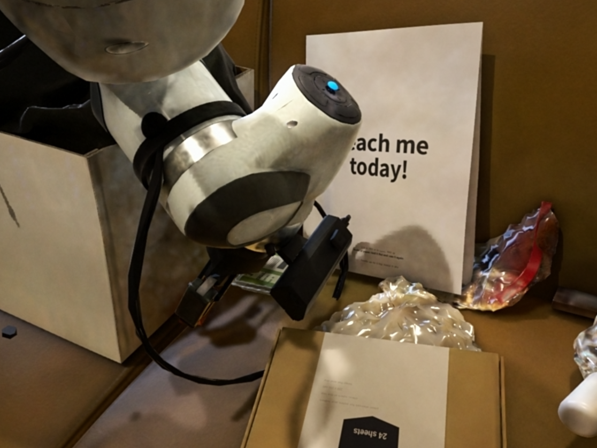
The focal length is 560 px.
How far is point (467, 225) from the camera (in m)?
0.671
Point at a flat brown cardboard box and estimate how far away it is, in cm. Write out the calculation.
Pixel: (344, 389)
Opposite edges: (253, 408), (506, 440)
Apparent span = sqrt((506 - 253)**2 + (440 - 408)**2) = 255 px
Actual span ~ 23.0 cm
Depth = focal length * actual span / apparent span = 560 * 23.0 / 255 = 50.5 cm
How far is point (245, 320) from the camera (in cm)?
69.8
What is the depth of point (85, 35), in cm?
20.5
